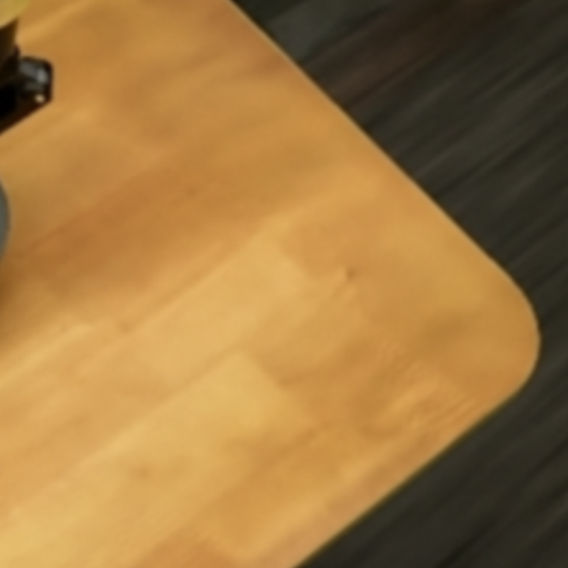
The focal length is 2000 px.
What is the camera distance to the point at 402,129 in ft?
8.195

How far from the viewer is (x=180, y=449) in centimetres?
136.6

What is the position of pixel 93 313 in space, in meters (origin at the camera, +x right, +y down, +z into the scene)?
(-0.134, 0.021, 1.406)

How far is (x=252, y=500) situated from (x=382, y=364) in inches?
5.94

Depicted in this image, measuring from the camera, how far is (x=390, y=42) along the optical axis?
2566 mm

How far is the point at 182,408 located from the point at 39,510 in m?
0.129

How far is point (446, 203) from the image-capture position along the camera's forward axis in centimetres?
245.3

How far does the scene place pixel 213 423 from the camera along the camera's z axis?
1382mm

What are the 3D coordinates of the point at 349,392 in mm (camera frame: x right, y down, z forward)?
(46, 77, 1420)

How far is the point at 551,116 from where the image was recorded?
2561mm

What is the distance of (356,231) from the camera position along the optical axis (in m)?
1.493

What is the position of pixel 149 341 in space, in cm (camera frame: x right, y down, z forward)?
(-9.4, 4.1, 140.5)

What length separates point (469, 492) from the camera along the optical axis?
2.252m

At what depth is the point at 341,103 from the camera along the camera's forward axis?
2.498 metres
